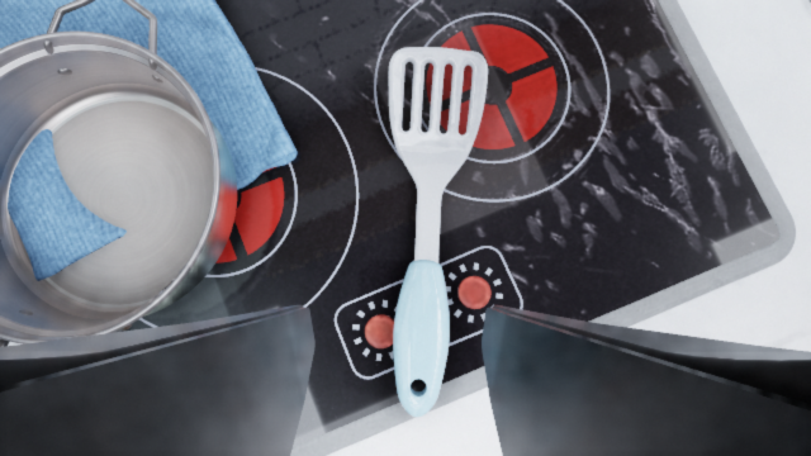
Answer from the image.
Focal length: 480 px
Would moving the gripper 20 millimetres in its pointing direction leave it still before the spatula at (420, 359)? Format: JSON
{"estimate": true}
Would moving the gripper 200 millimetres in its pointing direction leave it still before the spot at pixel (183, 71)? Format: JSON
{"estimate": false}
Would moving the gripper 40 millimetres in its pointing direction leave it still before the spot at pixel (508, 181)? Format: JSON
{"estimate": true}
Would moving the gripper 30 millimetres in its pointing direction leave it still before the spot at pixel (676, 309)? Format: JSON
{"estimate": true}
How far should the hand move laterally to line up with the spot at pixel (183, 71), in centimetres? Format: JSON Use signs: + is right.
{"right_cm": -8.5}
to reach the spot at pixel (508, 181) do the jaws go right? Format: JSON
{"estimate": true}
